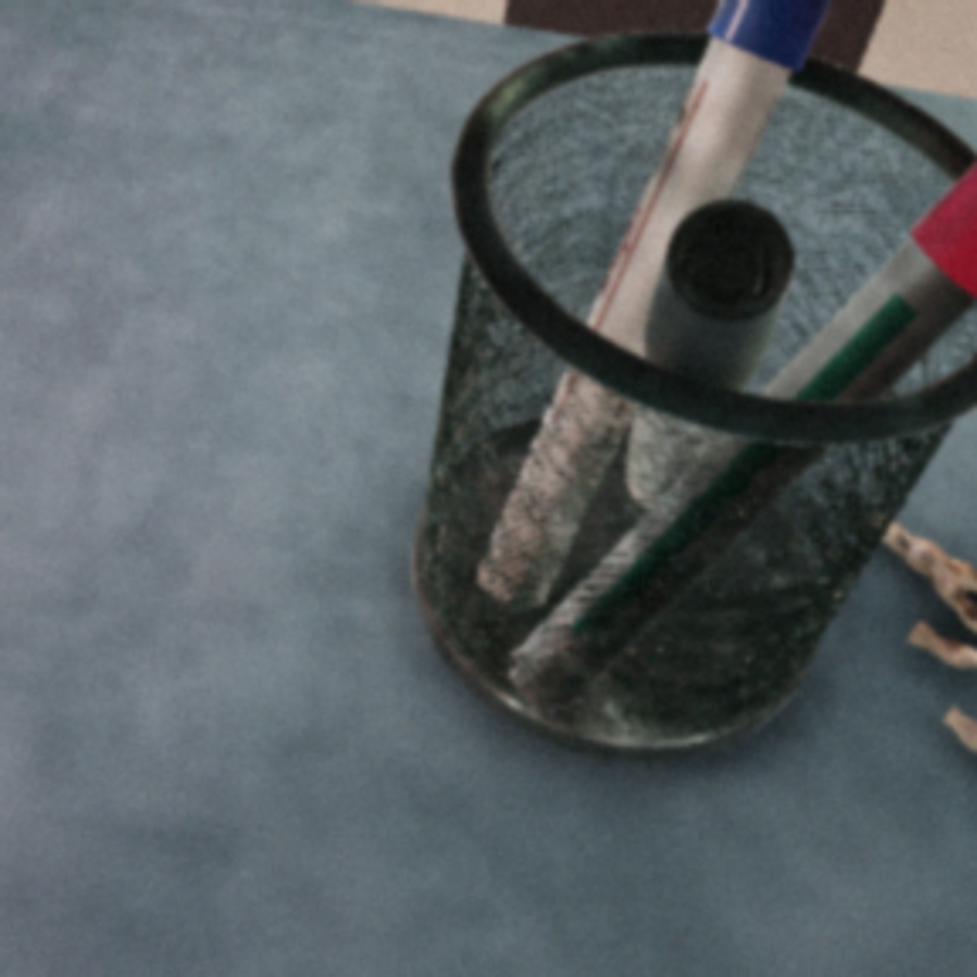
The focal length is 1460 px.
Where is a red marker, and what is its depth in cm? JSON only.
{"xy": [843, 371], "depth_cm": 21.9}
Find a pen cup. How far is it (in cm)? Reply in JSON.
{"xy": [775, 595], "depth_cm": 22.5}
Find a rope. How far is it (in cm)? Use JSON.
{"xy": [965, 578], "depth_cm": 29.8}
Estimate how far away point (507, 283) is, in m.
0.195
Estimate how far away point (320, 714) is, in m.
0.259
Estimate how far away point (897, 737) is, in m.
0.274
